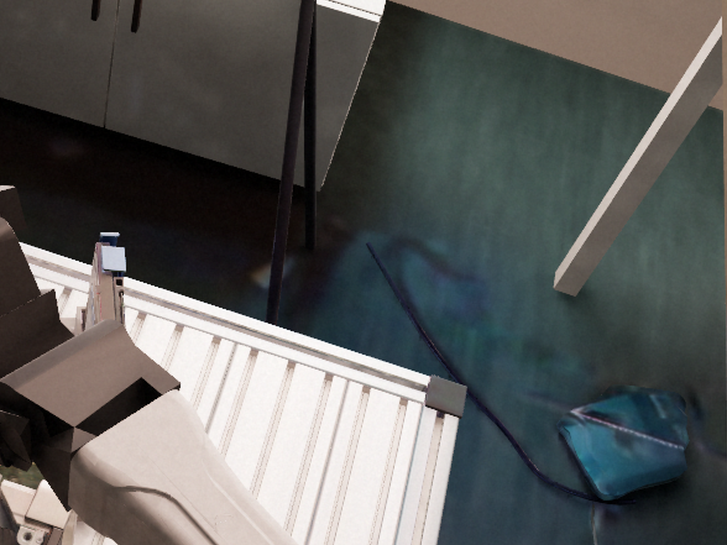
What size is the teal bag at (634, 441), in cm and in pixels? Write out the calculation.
True span ≈ 21.5 cm
Edge pixels: (608, 388), (657, 485)
Apparent span = sqrt((657 - 608)^2 + (485 - 388)^2) = 109 px
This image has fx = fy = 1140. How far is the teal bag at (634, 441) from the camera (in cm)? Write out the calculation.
Depth = focal length * true span / apparent span = 1140 * 21.5 / 109 = 224.9 cm
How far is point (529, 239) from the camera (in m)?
2.505
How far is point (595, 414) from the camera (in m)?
2.203
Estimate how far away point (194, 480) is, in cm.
52.0
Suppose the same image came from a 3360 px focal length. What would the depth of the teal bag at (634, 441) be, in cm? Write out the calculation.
Depth = focal length * true span / apparent span = 3360 * 21.5 / 109 = 662.8 cm
